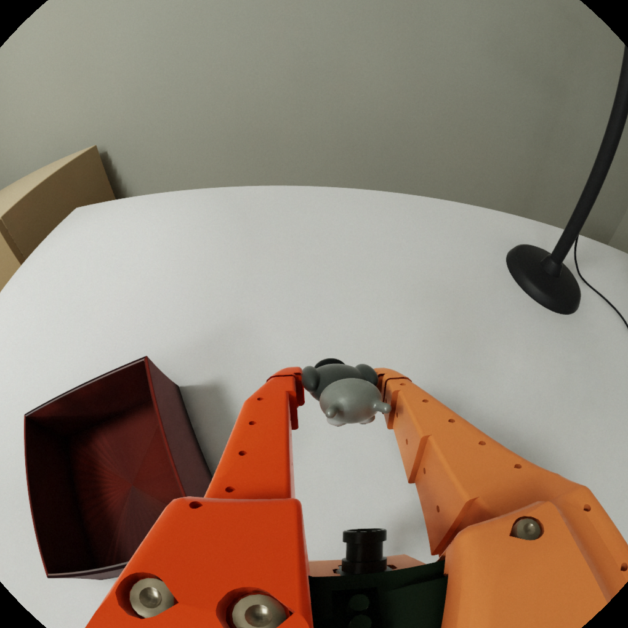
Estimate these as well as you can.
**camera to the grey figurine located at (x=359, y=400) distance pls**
63 millimetres

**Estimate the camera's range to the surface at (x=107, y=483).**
139 millimetres

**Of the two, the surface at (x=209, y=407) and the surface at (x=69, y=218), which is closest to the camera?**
The surface at (x=209, y=407)

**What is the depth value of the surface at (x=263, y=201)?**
376 millimetres

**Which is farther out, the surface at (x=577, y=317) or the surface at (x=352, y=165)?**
The surface at (x=352, y=165)

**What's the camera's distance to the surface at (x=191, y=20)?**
367 millimetres

